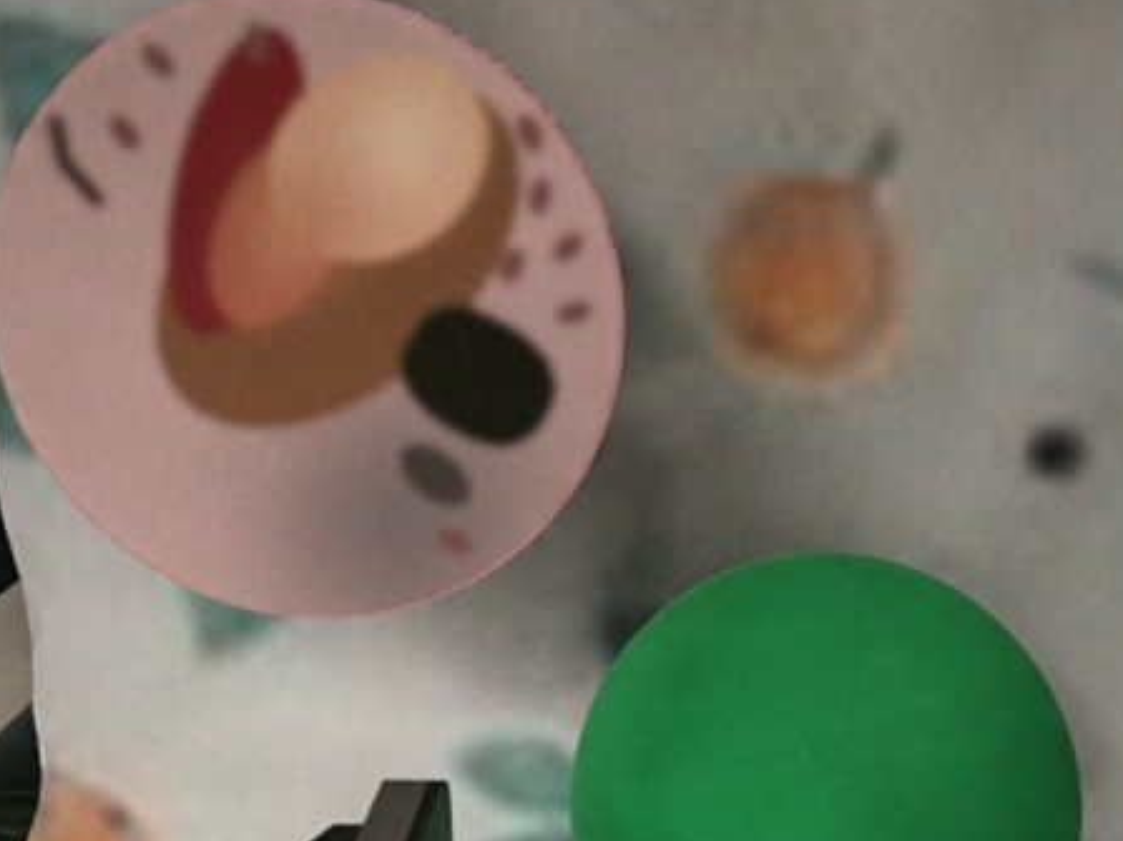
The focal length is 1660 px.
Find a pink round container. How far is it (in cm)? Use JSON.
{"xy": [290, 350], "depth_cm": 16.0}
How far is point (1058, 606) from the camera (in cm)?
22.3
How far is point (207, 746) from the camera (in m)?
0.228
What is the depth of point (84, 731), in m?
0.227
